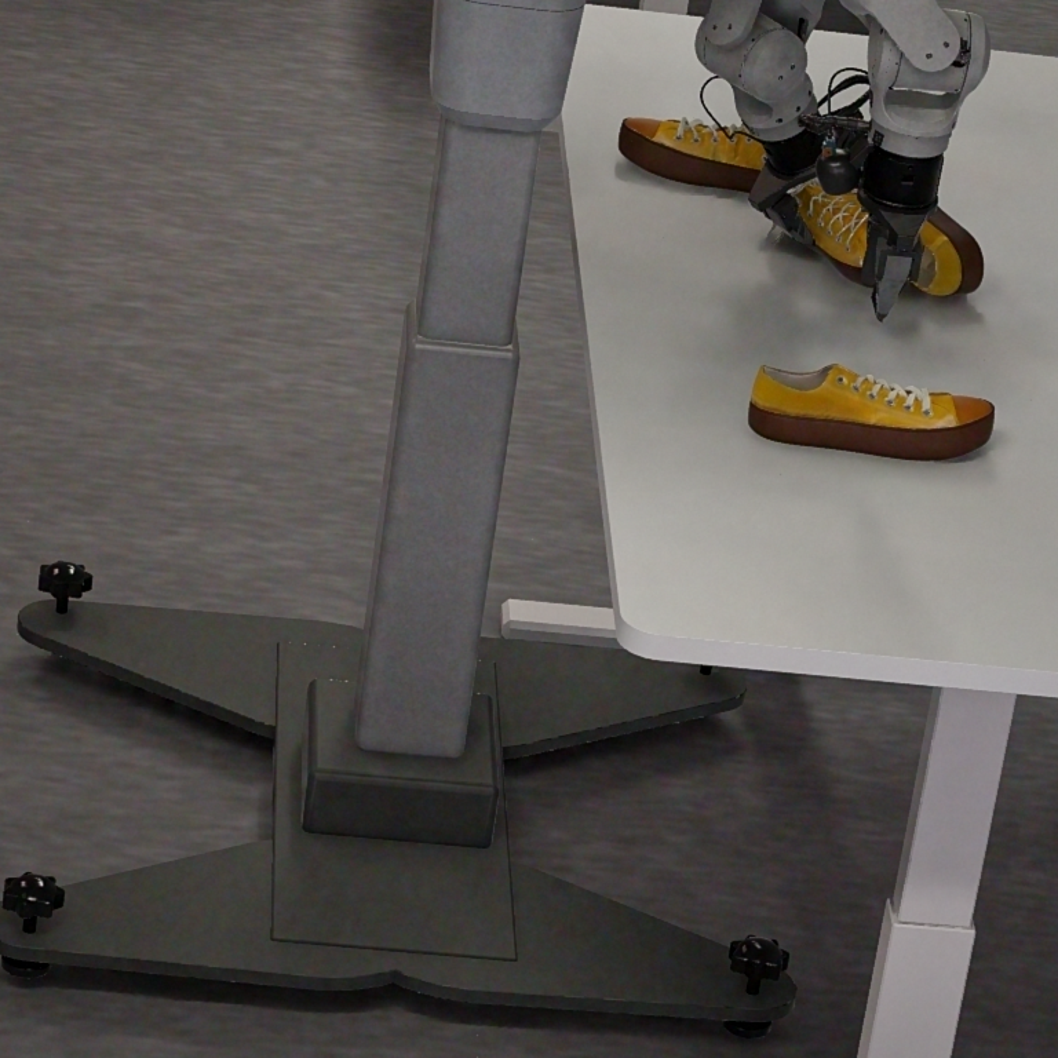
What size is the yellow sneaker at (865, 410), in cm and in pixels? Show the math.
True size ≈ 23.5 cm
Edges: (750, 395), (993, 428)
Size in pixels = √((993 - 750)² + (428 - 395)²) = 245 px
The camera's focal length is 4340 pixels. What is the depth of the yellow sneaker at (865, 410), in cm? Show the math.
Depth = focal length · true size / size in pixels = 4340 · 23.5 / 245 = 416.3 cm
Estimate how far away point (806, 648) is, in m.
3.754
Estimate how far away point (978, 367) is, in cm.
436.5
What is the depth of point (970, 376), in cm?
434.0
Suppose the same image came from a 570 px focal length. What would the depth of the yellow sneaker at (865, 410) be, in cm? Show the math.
Depth = focal length · true size / size in pixels = 570 · 23.5 / 245 = 54.7 cm
